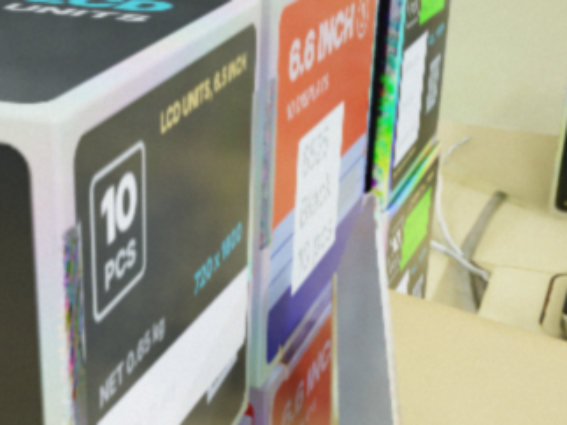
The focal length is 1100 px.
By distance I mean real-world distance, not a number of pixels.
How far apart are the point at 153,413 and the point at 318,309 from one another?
12.5cm

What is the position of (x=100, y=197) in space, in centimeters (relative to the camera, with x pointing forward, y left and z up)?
(15.3, 2.5, 0.2)

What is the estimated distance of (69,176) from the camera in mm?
142

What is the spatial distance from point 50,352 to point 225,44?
0.245ft

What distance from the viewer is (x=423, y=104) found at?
428 millimetres

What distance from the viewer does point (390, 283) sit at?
41.2cm

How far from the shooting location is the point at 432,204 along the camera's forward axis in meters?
0.474

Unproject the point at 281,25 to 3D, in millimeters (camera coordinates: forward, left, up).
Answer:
(238, 0, 40)

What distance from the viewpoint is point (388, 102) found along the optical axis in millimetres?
374

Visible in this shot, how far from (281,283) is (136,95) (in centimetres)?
11.5

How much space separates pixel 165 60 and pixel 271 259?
93 millimetres

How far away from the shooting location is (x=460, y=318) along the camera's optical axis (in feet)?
0.854

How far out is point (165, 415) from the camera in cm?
19.4

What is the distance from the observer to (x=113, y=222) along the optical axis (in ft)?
0.520

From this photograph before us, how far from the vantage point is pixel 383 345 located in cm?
17.8

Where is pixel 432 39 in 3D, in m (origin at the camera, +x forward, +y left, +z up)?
(0.424, -0.057, 0.066)
